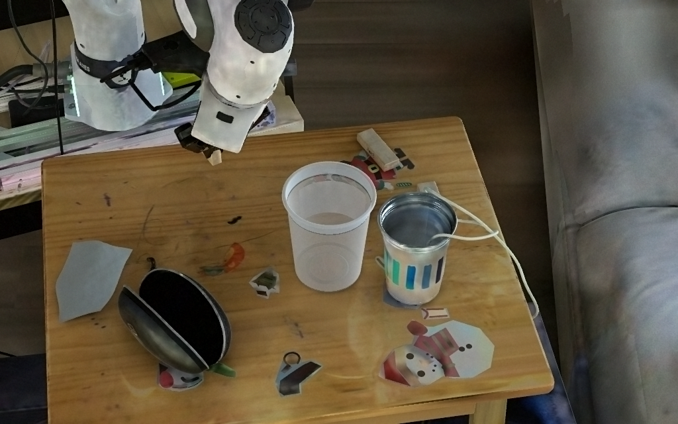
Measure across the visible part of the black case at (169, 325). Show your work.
Real span ~ 10.3 cm
Opposite edges: (148, 350), (203, 286)
Apparent span = sqrt((203 - 148)**2 + (350 - 286)**2) = 84 px
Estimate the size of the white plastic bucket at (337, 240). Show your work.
Real span ~ 16.6 cm
Opposite edges: (309, 287), (336, 161)
Apparent span = sqrt((336 - 309)**2 + (287 - 161)**2) = 129 px
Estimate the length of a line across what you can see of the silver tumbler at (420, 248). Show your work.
Real span ~ 14.3 cm
Opposite edges: (413, 191), (428, 301)
Apparent span = sqrt((428 - 413)**2 + (301 - 191)**2) = 111 px
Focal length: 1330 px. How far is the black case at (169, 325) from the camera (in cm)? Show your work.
Distance from the camera = focal length * real span / apparent span = 1330 * 10.3 / 84 = 163.1 cm
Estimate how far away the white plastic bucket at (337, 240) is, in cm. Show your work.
Distance from the camera = focal length * real span / apparent span = 1330 * 16.6 / 129 = 171.1 cm
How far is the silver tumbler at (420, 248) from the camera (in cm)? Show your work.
Distance from the camera = focal length * real span / apparent span = 1330 * 14.3 / 111 = 171.3 cm
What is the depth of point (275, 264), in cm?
175.1
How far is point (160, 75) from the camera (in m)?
2.25
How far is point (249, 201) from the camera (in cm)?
183.2
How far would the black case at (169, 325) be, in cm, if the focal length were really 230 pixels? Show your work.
Distance from the camera = focal length * real span / apparent span = 230 * 10.3 / 84 = 28.2 cm
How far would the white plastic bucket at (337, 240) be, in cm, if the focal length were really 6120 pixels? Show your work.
Distance from the camera = focal length * real span / apparent span = 6120 * 16.6 / 129 = 787.5 cm
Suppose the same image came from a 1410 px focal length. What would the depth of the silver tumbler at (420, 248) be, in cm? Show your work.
Distance from the camera = focal length * real span / apparent span = 1410 * 14.3 / 111 = 181.6 cm
